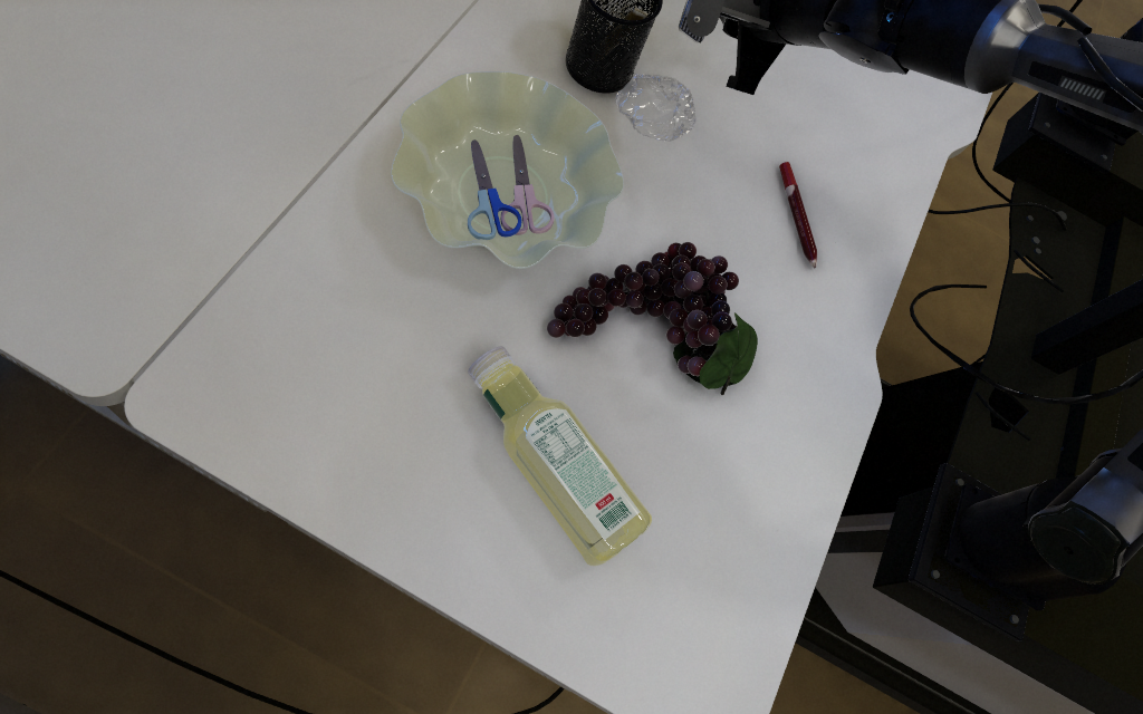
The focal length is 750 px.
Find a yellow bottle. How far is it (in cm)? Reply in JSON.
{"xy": [557, 455], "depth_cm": 61.8}
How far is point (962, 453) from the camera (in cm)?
82.8
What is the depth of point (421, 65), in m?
0.812
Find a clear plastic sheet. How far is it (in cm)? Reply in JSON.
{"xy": [674, 98], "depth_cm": 83.7}
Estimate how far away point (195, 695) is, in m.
1.187
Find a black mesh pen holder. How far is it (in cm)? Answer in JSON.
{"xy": [603, 79], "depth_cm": 83.0}
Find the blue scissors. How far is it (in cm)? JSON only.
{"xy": [480, 176], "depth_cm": 75.8}
